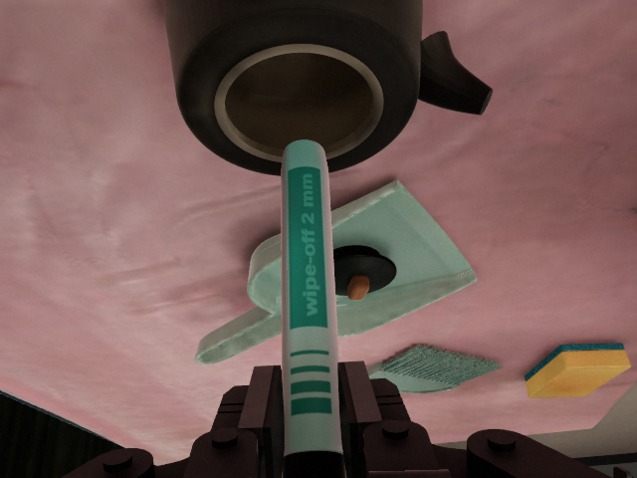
How far does the camera sit from the green brush seen at 441,366? (in inches)
24.0
How far away does the yellow sponge seen at 567,372 sit from the point where this was shot? (in inches)
23.4
Looking at this photo, what's the depth of pixel 318,233? (in inches)
7.2
